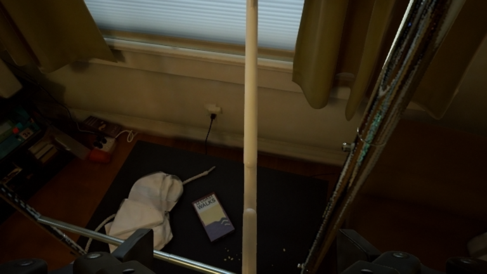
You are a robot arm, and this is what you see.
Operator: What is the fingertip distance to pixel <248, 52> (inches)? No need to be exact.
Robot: about 4 in
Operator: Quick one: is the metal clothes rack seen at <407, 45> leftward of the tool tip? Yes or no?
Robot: no
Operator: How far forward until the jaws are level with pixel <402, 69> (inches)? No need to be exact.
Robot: about 1 in
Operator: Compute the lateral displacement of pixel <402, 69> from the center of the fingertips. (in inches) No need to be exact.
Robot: right: 4 in
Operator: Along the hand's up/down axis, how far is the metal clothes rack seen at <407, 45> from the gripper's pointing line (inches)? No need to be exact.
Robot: up: 4 in
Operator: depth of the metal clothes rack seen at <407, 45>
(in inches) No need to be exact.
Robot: about 7 in
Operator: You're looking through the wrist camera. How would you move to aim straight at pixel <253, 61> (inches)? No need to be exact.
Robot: right: 0 in and up: 4 in
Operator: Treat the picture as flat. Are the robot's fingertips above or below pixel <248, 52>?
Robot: below
